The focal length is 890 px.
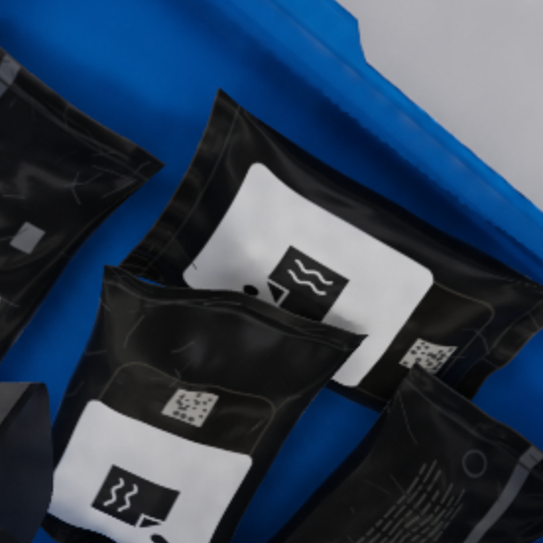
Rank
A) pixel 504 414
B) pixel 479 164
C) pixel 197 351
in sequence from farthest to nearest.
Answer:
pixel 504 414, pixel 197 351, pixel 479 164

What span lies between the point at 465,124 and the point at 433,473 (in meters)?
0.123

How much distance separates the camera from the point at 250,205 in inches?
11.37

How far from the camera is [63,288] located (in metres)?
0.328

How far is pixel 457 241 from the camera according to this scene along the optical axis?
29.1 cm

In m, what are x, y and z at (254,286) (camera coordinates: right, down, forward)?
(-0.005, 0.005, 0.299)

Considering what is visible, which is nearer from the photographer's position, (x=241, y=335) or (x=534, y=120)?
(x=241, y=335)

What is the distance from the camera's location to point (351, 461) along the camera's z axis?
318 millimetres

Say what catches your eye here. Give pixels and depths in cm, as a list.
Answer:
- black package [195, 463]: 30.4 cm

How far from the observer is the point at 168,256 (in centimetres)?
31.5

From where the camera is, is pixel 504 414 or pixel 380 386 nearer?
pixel 380 386

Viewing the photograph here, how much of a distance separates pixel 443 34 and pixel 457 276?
87 millimetres

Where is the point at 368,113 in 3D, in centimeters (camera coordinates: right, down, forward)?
(3.1, -5.0, 28.2)

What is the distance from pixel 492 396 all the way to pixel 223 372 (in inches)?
4.34

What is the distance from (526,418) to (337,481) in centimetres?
7.8

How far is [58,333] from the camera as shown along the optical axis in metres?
0.332

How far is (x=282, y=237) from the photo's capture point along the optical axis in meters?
0.288

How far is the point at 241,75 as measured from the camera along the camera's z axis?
1.011 ft
